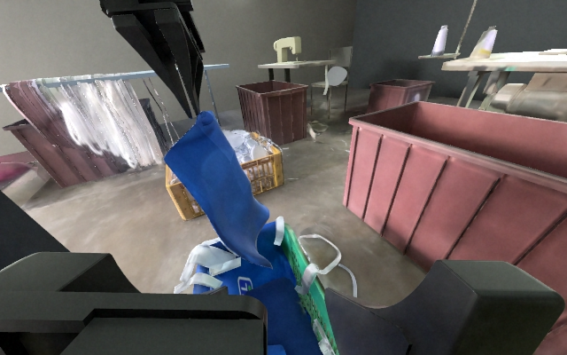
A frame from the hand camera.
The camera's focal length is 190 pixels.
At what distance from the camera does the point at 314,296 appear, in cm?
Answer: 58.9
How far is the point at 438,205 from where the picture was taken, in cm?
Answer: 65.8
How far back from the lens is the point at 260,112, in cm?
Answer: 179.4
